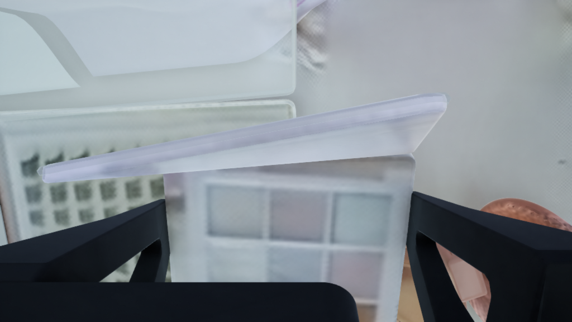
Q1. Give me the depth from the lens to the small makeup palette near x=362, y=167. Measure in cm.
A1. 14.8

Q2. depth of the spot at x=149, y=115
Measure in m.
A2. 0.217

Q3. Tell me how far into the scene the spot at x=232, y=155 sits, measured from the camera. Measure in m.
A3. 0.088

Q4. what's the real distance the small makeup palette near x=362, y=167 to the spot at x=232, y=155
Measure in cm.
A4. 6.8

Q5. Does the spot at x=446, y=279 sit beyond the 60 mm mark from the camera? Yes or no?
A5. yes

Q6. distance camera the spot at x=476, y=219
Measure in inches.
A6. 4.3

